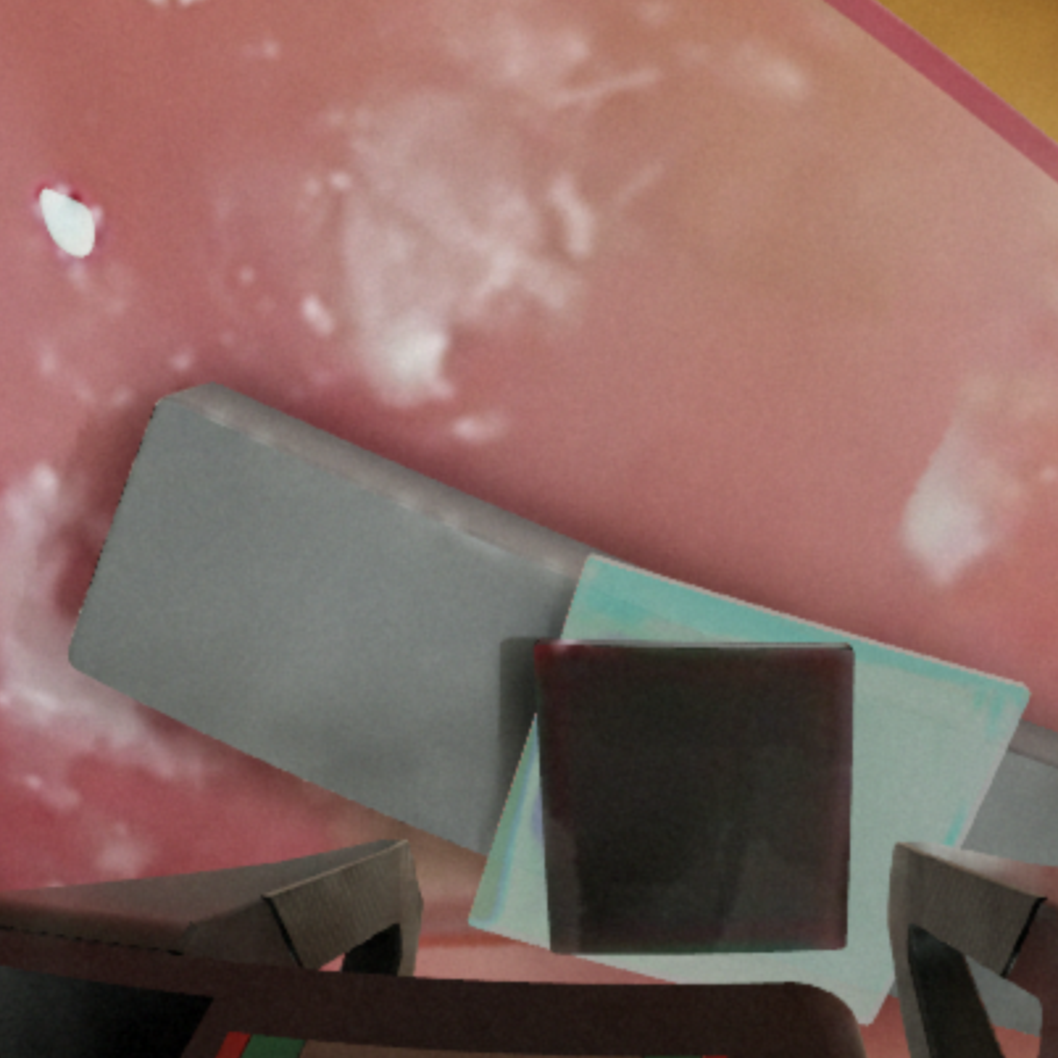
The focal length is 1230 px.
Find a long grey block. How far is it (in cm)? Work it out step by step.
Position in the image: (393, 667)
Opposite edges: (275, 765), (405, 467)
Apparent size = √((405 - 275)² + (765 - 467)²) = 325 px
Actual size ≈ 5.5 cm
Distance = focal length × actual size / apparent size = 1230 × 5.5 / 325 = 20.8 cm
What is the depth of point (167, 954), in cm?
8.1
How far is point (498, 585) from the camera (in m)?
0.188
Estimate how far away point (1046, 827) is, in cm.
19.4
